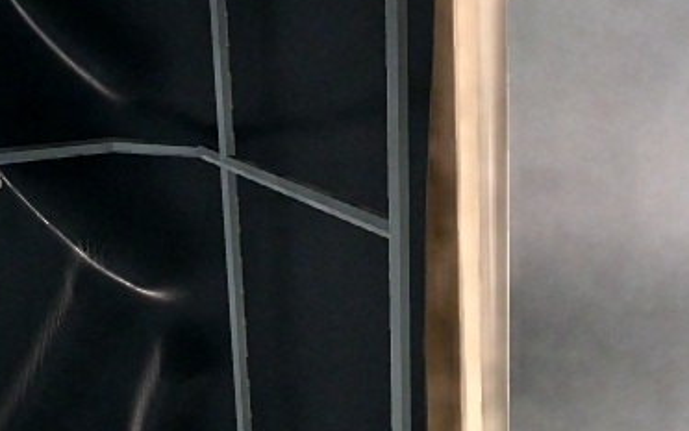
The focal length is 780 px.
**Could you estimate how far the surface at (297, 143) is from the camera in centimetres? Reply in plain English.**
That's 21.0 cm.

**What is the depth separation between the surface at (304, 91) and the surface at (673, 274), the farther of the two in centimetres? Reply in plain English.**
That's about 10.6 cm.

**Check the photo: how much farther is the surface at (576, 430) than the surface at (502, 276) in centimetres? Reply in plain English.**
My estimate is 26.5 cm.

